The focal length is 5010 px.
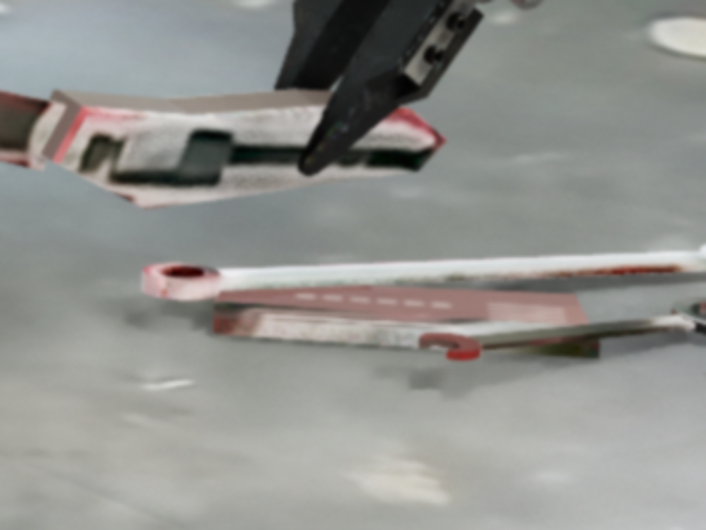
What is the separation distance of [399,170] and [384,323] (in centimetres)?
19.4

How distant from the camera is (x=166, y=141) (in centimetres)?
123.1

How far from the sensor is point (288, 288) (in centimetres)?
151.7

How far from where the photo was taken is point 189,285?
1498 millimetres

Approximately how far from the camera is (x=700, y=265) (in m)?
1.574

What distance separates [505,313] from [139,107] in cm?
30.8

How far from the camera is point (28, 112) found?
120.0cm

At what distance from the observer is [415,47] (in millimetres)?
1265

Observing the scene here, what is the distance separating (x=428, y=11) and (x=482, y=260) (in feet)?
0.981

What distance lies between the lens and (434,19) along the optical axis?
1265 mm

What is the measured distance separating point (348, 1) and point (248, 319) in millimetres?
231

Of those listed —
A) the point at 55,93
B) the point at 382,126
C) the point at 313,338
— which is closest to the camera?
the point at 55,93

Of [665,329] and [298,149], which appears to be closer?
[298,149]

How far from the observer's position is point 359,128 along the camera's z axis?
1276 millimetres

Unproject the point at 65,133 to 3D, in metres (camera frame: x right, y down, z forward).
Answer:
(-0.069, -0.032, 1.208)

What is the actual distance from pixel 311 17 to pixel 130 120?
0.080 metres

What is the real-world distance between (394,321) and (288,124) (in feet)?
0.795

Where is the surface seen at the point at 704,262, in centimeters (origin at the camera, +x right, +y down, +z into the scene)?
(11.1, -0.1, 157.4)

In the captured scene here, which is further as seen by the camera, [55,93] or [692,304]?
[692,304]

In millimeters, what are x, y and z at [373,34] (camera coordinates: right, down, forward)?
(5, -58, 1268)

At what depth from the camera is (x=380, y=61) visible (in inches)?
49.77

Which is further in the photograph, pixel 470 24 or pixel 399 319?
pixel 399 319

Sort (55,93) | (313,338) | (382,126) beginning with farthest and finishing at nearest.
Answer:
(313,338)
(382,126)
(55,93)
